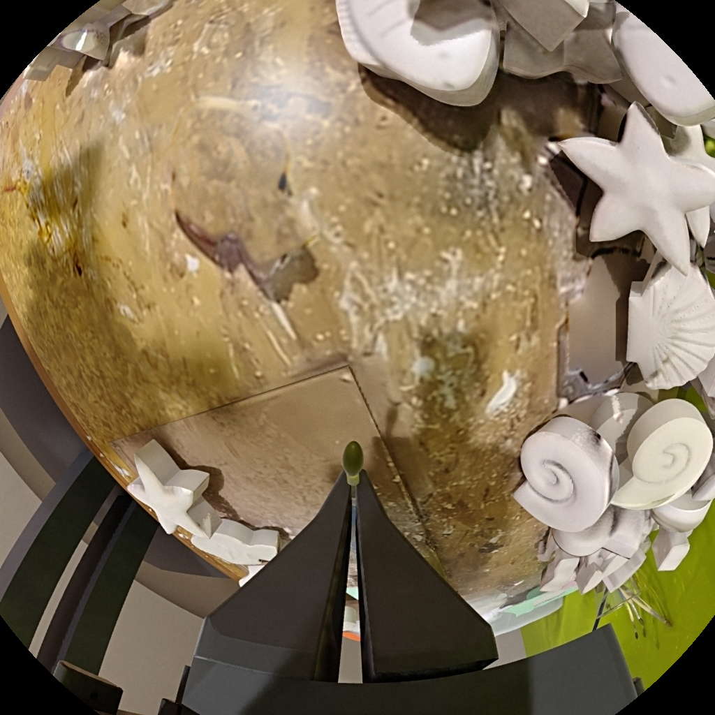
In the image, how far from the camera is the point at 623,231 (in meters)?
0.075

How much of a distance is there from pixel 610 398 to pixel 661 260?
3.72 inches

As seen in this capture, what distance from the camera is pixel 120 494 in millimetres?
344

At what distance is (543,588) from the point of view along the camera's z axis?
18.5 cm

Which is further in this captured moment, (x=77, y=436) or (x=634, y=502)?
(x=77, y=436)

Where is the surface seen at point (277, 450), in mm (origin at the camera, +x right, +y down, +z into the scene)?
(-44, 51, 158)

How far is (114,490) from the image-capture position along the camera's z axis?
34.2 centimetres

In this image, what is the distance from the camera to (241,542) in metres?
0.179

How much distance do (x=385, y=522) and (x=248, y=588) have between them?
0.037 m

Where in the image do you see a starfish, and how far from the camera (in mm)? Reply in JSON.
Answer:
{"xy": [625, 174], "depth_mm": 59}

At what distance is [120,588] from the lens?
0.726 ft

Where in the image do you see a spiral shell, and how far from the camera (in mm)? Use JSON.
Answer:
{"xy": [676, 452], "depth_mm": 91}

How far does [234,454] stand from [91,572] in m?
0.349

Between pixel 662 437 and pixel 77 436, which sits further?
pixel 77 436

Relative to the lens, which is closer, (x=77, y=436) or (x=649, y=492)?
(x=649, y=492)

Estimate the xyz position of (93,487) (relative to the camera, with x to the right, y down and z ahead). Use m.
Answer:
(-0.338, 0.167, 0.259)

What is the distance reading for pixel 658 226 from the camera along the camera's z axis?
0.060 m

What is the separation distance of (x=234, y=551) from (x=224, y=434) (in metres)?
0.113

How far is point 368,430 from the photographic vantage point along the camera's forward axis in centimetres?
14.9
